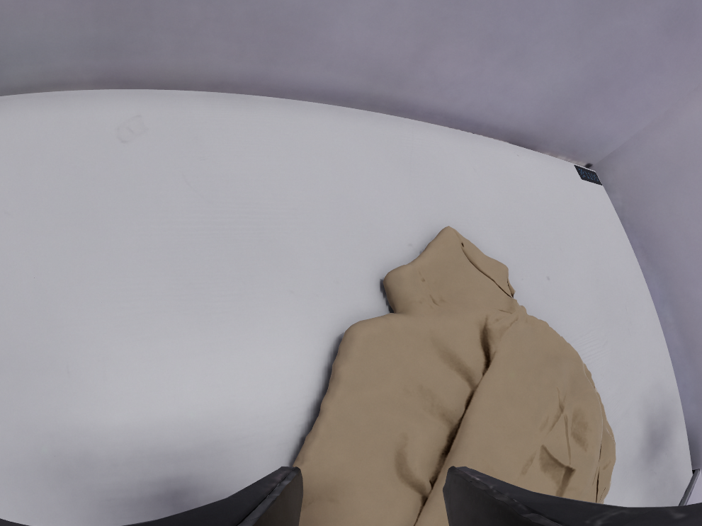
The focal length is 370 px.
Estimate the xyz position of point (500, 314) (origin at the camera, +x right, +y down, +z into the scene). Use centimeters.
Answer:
(13.1, 4.5, 30.6)

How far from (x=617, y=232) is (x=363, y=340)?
2.101 ft

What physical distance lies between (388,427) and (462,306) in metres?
0.122

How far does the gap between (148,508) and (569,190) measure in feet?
2.270

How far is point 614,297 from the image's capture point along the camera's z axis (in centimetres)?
49.3

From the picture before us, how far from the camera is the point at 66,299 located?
193 millimetres

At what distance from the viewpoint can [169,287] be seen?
0.754ft

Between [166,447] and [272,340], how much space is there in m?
0.102

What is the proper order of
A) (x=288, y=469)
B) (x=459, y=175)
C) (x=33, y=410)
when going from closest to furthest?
(x=288, y=469) → (x=33, y=410) → (x=459, y=175)

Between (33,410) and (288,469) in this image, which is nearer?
(288,469)

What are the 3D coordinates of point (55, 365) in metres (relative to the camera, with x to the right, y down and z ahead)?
(-0.183, 0.064, 0.174)

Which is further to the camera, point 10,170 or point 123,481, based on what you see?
point 10,170

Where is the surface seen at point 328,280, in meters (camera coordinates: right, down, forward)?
(-0.017, 0.014, 0.286)

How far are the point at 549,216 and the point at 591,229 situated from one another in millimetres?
137

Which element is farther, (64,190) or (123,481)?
(64,190)

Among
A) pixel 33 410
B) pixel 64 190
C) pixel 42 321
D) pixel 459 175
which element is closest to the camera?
pixel 33 410

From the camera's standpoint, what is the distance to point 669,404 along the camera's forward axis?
0.477m

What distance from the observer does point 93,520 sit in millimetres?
146

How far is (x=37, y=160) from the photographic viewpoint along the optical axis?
0.698 feet

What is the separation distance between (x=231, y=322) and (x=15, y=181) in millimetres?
207

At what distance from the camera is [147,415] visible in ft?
0.626

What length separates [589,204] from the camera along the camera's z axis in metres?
0.581

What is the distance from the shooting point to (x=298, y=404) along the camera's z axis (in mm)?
236
